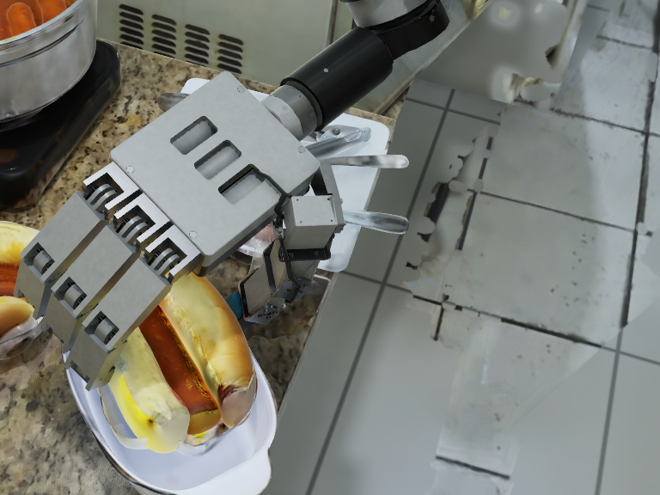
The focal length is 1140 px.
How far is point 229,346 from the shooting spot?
0.83 metres

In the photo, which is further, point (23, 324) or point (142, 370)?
point (23, 324)

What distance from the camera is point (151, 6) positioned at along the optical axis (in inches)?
52.59

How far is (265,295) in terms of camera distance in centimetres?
84.9

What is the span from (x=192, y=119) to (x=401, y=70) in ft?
2.33

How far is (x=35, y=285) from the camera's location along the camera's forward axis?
79.2cm

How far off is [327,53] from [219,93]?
0.09 meters

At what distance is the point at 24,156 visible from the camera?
1042mm

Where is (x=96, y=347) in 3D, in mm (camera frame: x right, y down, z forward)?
(-158, 68, 772)

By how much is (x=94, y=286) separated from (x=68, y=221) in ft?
0.16

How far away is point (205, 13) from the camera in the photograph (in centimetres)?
131.3

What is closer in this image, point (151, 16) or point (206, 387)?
point (206, 387)

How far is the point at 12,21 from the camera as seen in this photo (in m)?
1.09

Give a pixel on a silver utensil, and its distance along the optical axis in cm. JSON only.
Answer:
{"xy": [357, 161], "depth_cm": 111.8}

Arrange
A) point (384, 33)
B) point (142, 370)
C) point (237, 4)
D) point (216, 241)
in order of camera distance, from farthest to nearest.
1. point (237, 4)
2. point (384, 33)
3. point (142, 370)
4. point (216, 241)

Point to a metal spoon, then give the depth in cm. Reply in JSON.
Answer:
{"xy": [394, 225], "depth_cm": 105.7}

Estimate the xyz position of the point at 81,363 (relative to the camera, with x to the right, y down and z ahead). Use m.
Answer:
(-0.174, 0.081, 0.796)

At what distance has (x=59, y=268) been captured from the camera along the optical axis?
2.539ft

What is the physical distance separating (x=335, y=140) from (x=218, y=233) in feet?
1.24

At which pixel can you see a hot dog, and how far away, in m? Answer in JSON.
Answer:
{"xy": [206, 325], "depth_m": 0.843}
